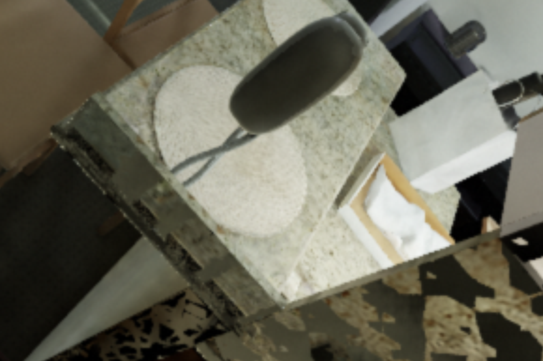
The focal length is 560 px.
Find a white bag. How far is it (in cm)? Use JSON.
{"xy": [440, 126], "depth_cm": 171.7}
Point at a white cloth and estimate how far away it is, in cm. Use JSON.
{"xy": [396, 217], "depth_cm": 155.1}
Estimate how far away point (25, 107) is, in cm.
124.9
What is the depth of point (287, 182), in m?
1.22
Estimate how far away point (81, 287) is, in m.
1.88
